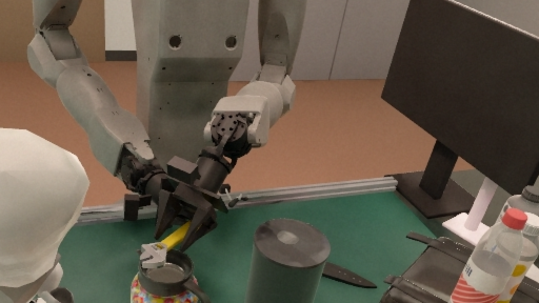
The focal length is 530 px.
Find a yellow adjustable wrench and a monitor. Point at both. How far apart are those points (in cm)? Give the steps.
Yellow adjustable wrench: at (150, 260), depth ~ 79.2 cm
Monitor: at (464, 54), depth ~ 122.5 cm
Difference in the image plane ~ 78.6 cm
Depth difference = 122.5 - 79.2 = 43.3 cm
Total distance = sqrt(difference in the image plane**2 + depth difference**2) = sqrt(78.6**2 + 43.3**2) = 89.7 cm
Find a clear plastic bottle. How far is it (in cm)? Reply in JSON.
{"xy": [493, 277], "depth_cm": 77.7}
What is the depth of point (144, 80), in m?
1.205
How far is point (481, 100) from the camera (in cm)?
119.6
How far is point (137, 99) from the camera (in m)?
1.305
